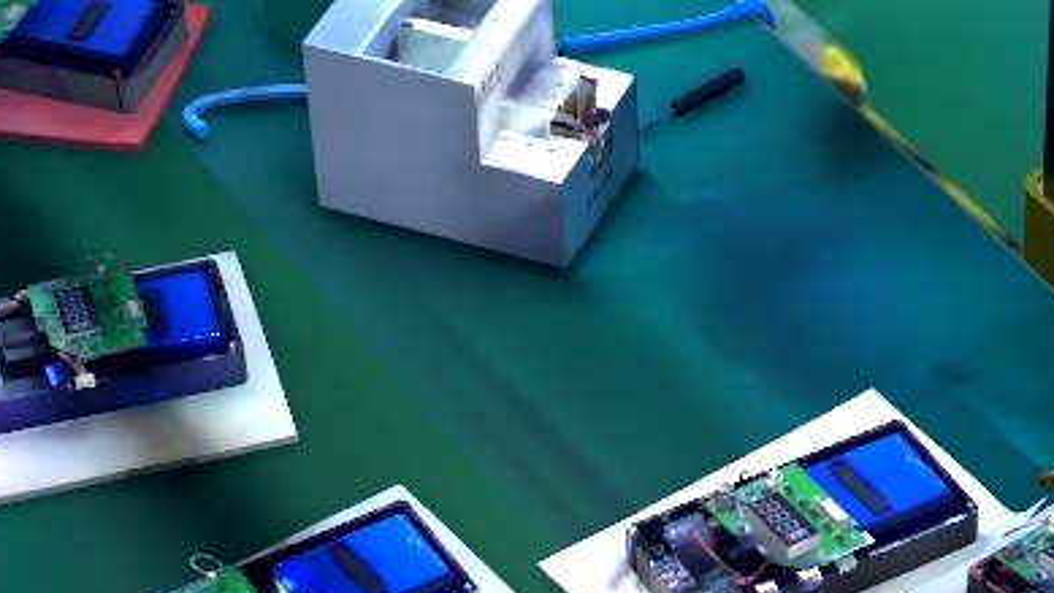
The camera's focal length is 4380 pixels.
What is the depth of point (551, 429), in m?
2.818
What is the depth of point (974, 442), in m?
2.791
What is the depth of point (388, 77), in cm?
286.9
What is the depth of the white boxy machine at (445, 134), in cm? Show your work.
Actual size ≈ 22.3 cm
Endpoints: (311, 134), (639, 134)
Apparent size = 639 - 311 = 328 px
Depth = focal length * actual size / apparent size = 4380 * 22.3 / 328 = 297.8 cm
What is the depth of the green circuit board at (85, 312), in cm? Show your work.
Actual size ≈ 6.9 cm
Endpoints: (38, 330), (137, 294)
Apparent size = sqrt((137 - 38)^2 + (330 - 294)^2) = 105 px
Depth = focal length * actual size / apparent size = 4380 * 6.9 / 105 = 287.8 cm
